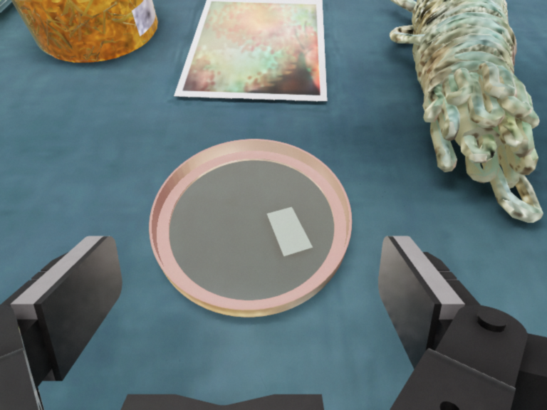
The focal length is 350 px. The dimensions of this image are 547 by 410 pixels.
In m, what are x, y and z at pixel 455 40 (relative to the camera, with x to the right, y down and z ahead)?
(0.094, -0.085, 0.183)

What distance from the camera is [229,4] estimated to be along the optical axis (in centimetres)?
27.3

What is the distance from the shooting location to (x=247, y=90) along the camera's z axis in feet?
0.703

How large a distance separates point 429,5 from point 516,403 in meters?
0.229

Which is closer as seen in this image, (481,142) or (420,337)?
(420,337)

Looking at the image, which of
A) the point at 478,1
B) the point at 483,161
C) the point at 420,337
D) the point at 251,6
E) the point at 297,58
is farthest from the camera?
the point at 251,6

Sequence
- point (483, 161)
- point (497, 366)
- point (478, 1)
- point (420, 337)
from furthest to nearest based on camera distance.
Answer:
point (478, 1), point (483, 161), point (420, 337), point (497, 366)

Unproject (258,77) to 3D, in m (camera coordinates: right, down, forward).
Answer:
(-0.009, -0.079, 0.221)

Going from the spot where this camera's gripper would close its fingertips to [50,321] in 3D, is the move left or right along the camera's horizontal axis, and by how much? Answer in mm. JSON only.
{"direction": "left", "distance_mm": 43}

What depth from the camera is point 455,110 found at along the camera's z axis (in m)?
0.162

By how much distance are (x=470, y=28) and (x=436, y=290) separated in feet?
0.532

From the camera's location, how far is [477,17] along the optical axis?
0.601ft

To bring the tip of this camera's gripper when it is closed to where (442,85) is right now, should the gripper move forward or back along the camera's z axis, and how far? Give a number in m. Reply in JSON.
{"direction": "forward", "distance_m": 0.050}

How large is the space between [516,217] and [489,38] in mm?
90

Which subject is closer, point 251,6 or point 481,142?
point 481,142

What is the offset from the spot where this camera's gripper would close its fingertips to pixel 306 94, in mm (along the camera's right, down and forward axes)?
(28, -83, 92)

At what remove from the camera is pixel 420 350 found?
0.084 metres

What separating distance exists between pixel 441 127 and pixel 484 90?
2.3cm

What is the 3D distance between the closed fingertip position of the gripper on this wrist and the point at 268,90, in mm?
127

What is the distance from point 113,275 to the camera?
0.367ft

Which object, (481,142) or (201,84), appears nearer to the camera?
(481,142)

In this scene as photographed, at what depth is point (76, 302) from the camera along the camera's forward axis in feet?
0.298

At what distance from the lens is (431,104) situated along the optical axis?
0.562ft

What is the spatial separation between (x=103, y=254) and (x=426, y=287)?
8.9cm

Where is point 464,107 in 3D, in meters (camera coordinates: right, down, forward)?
(0.088, -0.045, 0.163)

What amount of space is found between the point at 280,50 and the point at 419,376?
22.8 cm

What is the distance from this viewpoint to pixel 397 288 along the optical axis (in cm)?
10.0
